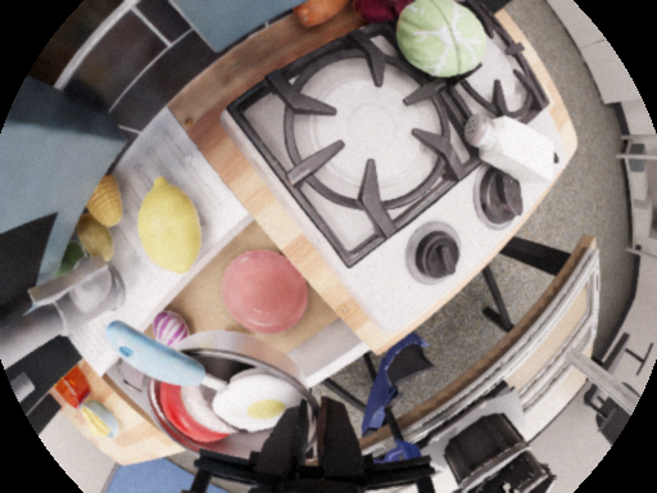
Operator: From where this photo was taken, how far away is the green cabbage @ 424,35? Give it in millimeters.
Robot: 88 millimeters
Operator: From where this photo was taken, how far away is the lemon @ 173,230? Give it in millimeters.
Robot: 120 millimeters
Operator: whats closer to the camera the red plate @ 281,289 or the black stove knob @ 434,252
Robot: the black stove knob
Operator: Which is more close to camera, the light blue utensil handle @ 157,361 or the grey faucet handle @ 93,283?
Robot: the light blue utensil handle
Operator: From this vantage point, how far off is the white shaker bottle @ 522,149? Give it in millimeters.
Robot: 115 millimeters
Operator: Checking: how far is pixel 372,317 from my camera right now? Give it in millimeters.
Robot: 177 millimeters
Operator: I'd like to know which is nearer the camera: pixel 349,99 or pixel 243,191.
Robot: pixel 349,99
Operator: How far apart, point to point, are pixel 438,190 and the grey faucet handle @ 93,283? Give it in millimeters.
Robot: 252 millimeters
